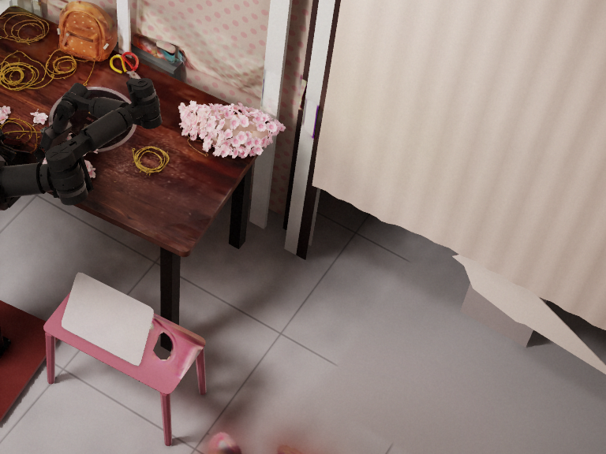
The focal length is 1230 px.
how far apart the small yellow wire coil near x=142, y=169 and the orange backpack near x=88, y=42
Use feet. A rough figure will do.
Measured in 3D, the distance from the small yellow wire coil near x=142, y=169 to the orange backpack near x=88, y=42 is 2 feet.

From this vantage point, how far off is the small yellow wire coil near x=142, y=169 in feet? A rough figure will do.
The estimated depth of the small yellow wire coil near x=142, y=169 from the camera is 14 feet.

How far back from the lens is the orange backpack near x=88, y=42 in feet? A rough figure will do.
The distance between the lens and the orange backpack near x=88, y=42 is 15 feet.

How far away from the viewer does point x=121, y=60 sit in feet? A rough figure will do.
The depth of point x=121, y=60 is 15 feet.

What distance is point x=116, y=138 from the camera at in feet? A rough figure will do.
Looking through the camera, point x=116, y=138 is about 14 feet away.

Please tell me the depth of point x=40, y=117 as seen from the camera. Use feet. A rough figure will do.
The distance from the camera to point x=40, y=117 comes out to 14 feet.

